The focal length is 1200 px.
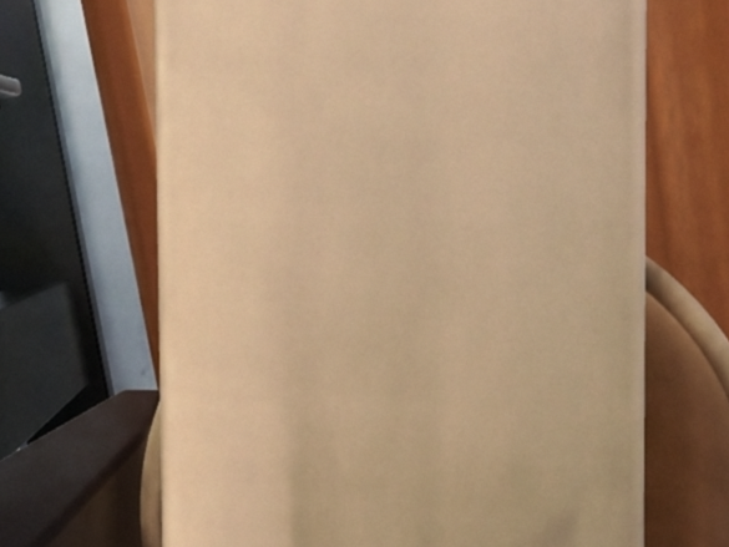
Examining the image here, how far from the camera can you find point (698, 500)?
99 mm

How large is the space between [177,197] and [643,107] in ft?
0.092

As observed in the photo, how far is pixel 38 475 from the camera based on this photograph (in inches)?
3.29

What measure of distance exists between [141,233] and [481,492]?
11.6cm

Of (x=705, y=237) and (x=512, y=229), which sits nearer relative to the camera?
(x=512, y=229)

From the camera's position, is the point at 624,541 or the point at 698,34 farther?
the point at 698,34

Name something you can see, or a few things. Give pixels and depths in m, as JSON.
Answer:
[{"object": "wooden rectangular block", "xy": [429, 360], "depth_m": 0.072}]

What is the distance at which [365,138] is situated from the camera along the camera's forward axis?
71 mm

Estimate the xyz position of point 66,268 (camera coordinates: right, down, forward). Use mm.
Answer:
(-224, -4, 886)

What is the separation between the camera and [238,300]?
0.071 metres

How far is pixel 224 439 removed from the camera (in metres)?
0.072

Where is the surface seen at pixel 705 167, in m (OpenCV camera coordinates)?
(0.049, -0.015, 0.178)

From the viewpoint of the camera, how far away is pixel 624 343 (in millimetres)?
72

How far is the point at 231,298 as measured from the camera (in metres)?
0.071

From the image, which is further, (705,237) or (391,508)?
(705,237)

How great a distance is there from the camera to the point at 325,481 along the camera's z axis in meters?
0.072
